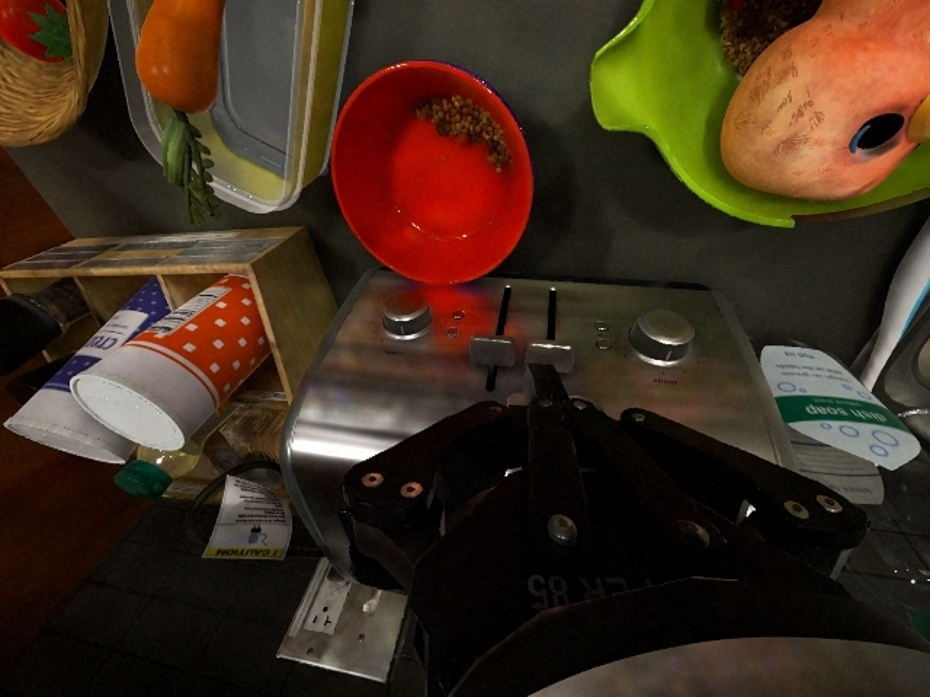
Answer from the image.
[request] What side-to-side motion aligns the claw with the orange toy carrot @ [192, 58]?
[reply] 0.201 metres left.
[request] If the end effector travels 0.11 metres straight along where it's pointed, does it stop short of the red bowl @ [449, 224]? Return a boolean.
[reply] True
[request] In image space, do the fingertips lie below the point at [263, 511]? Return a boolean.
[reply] False.
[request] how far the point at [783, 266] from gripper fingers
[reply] About 0.254 metres straight-line.
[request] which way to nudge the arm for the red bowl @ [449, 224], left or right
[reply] Left.
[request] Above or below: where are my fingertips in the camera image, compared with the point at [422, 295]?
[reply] In the camera image, the fingertips are below the point at [422, 295].
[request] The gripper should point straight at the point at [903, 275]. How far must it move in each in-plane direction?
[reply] Move 0.272 metres right and 0.038 metres up to align with the point at [903, 275].
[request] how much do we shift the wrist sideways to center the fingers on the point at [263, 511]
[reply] Probably 0.222 metres left.
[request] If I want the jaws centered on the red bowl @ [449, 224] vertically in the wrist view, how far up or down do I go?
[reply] Should be 0.071 metres up.
